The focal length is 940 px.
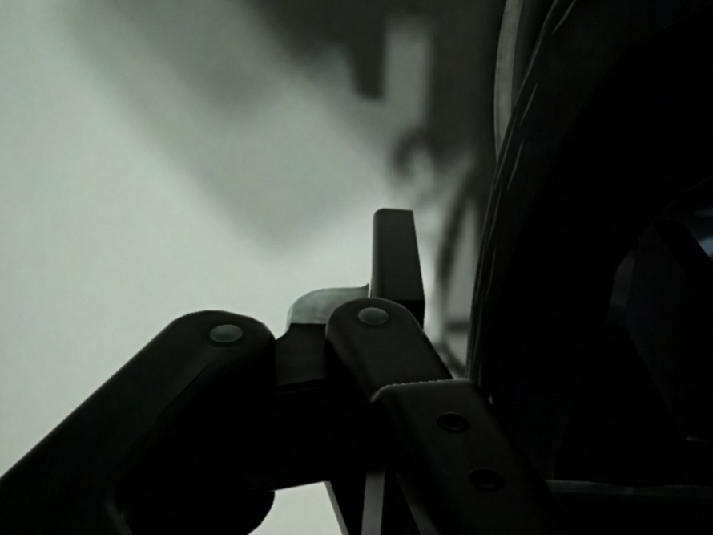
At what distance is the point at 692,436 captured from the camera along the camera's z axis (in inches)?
5.50

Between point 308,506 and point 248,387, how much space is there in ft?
0.575

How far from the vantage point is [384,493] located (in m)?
0.100

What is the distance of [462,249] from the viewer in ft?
0.761

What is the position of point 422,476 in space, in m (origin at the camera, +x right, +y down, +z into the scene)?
(0.006, 0.019, 0.088)

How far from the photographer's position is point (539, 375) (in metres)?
0.141

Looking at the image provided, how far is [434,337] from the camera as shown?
244mm

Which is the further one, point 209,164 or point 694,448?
point 209,164

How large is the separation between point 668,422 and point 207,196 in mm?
125

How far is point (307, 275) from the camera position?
246 mm

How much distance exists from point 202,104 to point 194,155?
1.4 centimetres

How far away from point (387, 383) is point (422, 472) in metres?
0.021

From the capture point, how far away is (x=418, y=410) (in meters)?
0.096

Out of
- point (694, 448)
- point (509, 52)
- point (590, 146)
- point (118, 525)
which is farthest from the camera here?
point (694, 448)

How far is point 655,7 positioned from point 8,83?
0.606 feet

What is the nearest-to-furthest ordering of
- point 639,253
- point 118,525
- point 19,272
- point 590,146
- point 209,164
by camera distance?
point 118,525
point 590,146
point 639,253
point 209,164
point 19,272

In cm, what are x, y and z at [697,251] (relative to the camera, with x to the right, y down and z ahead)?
(5.4, -0.3, 15.0)

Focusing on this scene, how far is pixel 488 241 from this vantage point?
150 millimetres

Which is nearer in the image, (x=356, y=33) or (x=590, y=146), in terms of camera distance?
(x=590, y=146)

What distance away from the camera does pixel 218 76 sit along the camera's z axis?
22.9 cm

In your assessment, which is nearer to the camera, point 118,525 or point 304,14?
point 118,525

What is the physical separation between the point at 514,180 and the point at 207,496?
61 mm

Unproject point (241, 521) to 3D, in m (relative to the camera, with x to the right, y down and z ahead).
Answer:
(-0.015, 0.032, 0.120)
